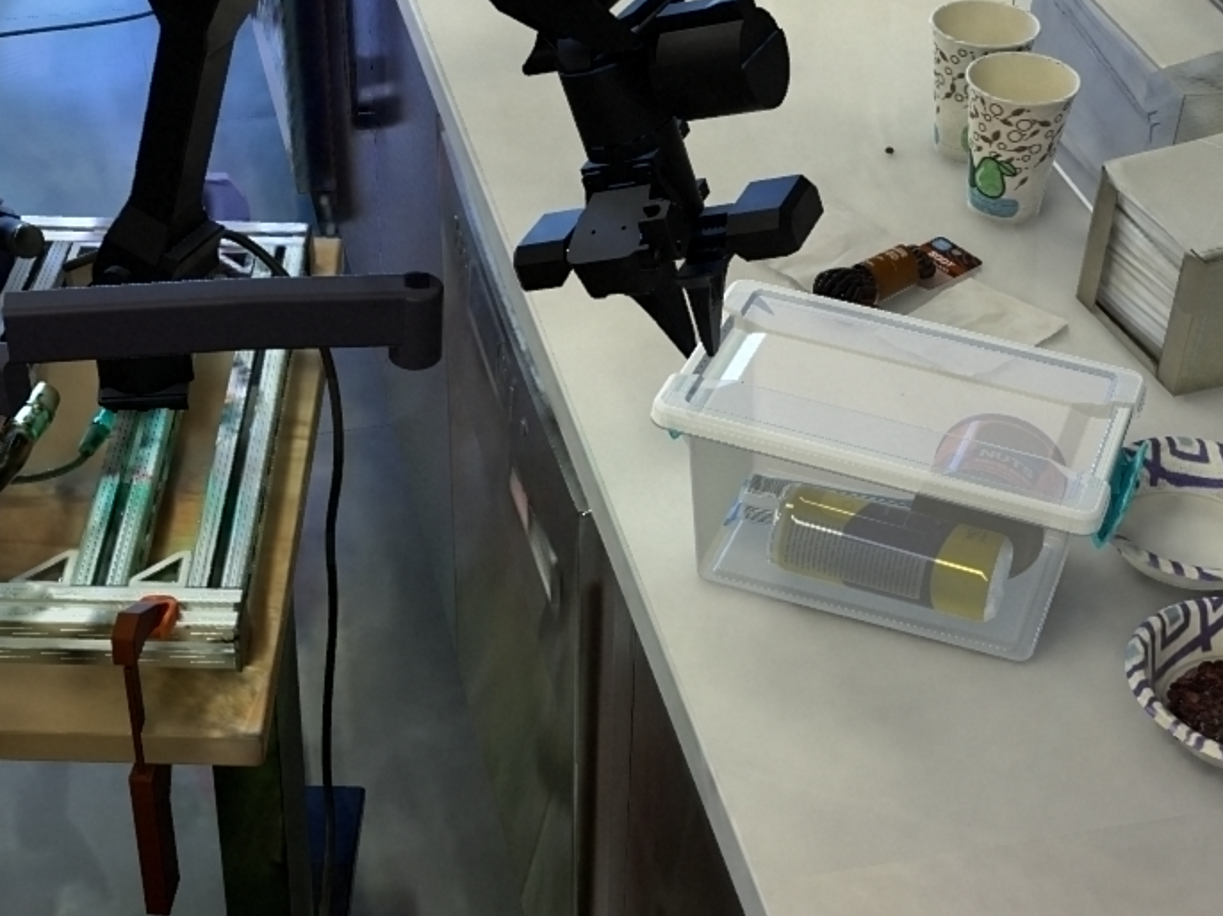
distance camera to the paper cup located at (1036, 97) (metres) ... 1.73
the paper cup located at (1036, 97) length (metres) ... 0.13
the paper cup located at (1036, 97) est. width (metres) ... 0.07
